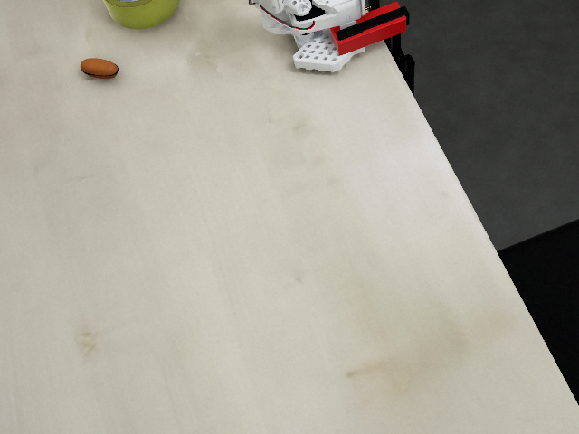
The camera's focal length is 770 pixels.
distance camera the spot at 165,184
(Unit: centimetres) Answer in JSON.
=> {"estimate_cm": 91.6}
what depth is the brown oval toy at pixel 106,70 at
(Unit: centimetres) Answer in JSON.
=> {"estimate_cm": 97.2}
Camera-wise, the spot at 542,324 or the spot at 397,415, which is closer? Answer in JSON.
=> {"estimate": "spot at 397,415"}
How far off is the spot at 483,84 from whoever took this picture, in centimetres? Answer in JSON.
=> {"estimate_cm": 178.0}
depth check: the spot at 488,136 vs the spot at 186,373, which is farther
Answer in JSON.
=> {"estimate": "spot at 488,136"}
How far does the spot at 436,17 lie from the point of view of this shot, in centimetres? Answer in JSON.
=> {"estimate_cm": 187.7}
